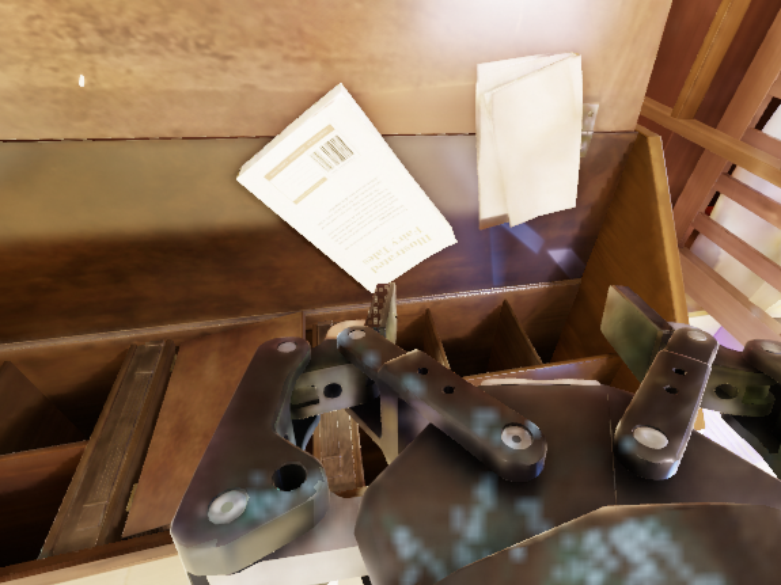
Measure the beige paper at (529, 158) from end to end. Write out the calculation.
Real span ~ 18.0 cm
Edges: (529, 55), (529, 219)
Span in the image = 219 - 55 = 164 px
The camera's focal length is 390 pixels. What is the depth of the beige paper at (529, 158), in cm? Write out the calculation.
Distance from the camera = focal length * real span / span in the image = 390 * 18.0 / 164 = 42.8 cm
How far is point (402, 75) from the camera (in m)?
0.367
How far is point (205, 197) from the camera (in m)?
0.387
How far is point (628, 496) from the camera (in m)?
0.070
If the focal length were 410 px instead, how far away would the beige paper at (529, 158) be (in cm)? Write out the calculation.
Distance from the camera = focal length * real span / span in the image = 410 * 18.0 / 164 = 45.0 cm
